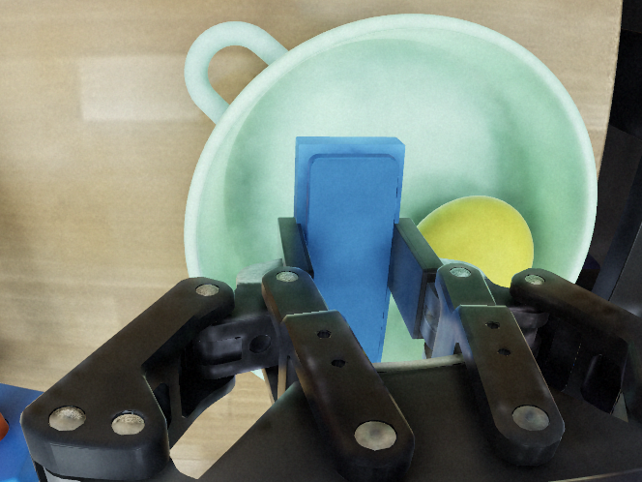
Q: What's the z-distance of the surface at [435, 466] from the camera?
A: 3.1 inches
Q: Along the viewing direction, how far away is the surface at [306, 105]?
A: 8.5 inches
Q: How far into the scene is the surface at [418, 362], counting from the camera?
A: 4.1 inches
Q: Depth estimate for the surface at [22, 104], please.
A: 8.0 inches
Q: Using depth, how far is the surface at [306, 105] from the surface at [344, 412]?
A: 6.2 inches
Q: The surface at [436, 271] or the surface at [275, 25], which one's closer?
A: the surface at [436, 271]
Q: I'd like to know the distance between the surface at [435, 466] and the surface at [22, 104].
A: 8.3 inches
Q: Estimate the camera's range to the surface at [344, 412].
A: 3.2 inches
